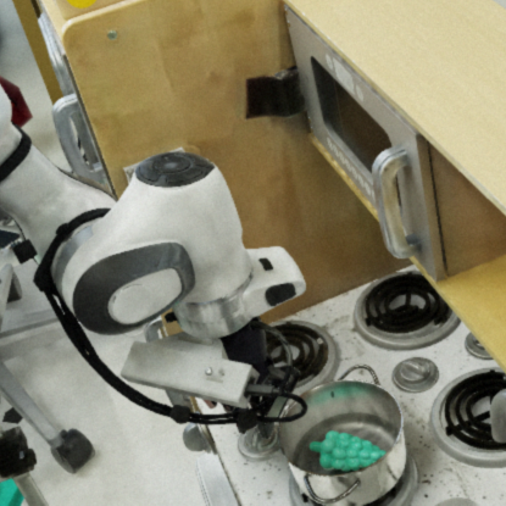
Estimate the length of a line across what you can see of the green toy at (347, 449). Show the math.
Physical size ~ 3.8 cm
Endpoints: (346, 471), (349, 434)
Size in pixels = sqrt((349 - 346)**2 + (471 - 434)**2) = 37 px
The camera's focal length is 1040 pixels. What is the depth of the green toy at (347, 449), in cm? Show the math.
Distance = focal length * physical size / size in pixels = 1040 * 3.8 / 37 = 106.8 cm
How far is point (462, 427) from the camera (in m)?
1.10
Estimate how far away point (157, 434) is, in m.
1.98
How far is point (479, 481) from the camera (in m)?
1.06
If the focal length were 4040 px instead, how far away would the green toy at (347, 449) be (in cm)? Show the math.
Distance = focal length * physical size / size in pixels = 4040 * 3.8 / 37 = 414.9 cm
